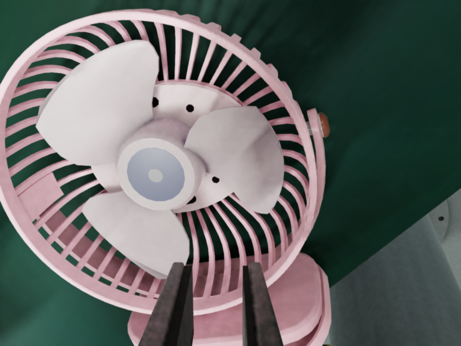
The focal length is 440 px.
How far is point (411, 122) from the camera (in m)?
0.246
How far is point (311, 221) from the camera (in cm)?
20.0
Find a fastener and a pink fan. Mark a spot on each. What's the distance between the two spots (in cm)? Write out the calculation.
Fastener: pixel (326, 131), depth ≈ 20.4 cm
Pink fan: pixel (133, 131), depth ≈ 22.2 cm
Difference in the image plane ≈ 9.4 cm
Depth difference = 22.2 - 20.4 = 1.8 cm
Total distance = √(difference in the image plane² + depth difference²) = √(9.4² + 1.8²) = 9.6 cm
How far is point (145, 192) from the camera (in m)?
0.223
